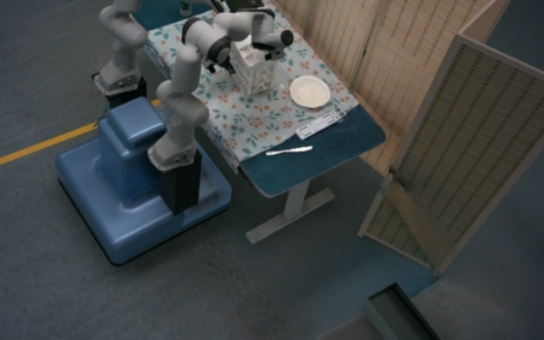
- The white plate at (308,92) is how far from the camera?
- 12.0 ft
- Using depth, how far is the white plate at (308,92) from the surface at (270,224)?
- 2.6 ft
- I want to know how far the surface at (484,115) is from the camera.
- 9.4 ft
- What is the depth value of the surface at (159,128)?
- 11.1 ft
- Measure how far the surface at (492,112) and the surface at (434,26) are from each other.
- 2.3 ft
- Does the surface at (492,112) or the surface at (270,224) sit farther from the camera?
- the surface at (270,224)
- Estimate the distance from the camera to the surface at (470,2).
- 10.3 ft
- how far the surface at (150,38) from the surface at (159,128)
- 1.9 ft
